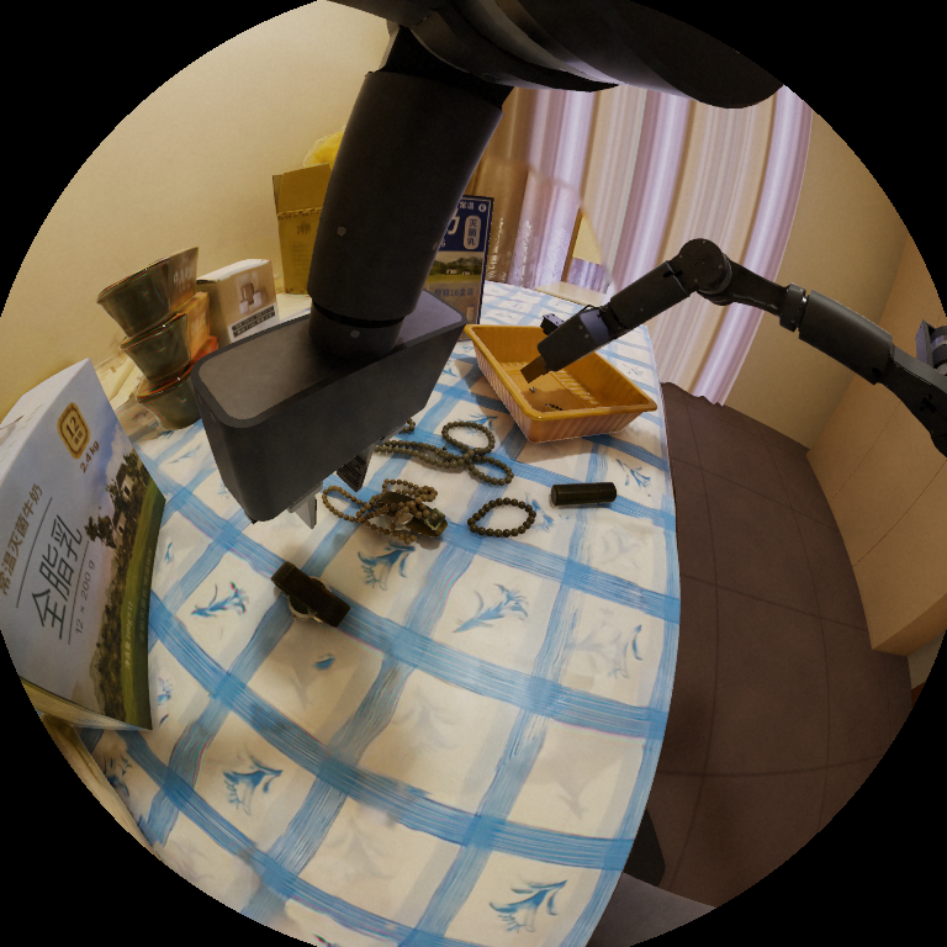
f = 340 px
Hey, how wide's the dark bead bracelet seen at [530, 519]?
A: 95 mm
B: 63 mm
B

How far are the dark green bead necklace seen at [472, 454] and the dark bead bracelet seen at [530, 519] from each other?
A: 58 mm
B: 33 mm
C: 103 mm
C

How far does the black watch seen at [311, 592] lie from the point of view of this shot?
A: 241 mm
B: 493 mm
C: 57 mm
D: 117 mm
A

